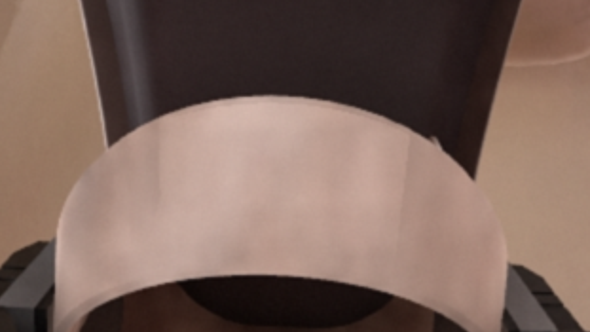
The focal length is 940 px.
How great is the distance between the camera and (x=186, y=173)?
0.101 metres

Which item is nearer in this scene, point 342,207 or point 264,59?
point 342,207

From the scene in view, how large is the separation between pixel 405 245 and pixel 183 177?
0.99 inches

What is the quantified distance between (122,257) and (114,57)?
0.061 meters

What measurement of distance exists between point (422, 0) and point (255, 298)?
6.8cm

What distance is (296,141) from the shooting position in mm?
99

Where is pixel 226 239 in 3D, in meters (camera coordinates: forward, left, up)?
(0.099, 0.007, -0.008)

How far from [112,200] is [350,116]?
0.028 m

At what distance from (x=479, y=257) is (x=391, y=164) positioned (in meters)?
0.018

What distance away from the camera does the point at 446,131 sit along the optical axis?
0.523 feet

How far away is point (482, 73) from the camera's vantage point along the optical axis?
15.5 cm

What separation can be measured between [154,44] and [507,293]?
6.8 cm

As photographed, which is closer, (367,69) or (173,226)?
(173,226)

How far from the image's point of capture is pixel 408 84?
0.155 meters

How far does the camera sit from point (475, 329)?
0.108 meters

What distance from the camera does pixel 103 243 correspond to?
10.6 cm

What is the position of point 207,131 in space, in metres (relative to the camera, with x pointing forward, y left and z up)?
(0.100, 0.009, 0.004)

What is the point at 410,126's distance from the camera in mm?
159

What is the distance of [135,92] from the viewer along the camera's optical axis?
15.8 cm

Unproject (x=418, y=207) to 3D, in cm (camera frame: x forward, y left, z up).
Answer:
(10.2, -1.4, -0.5)
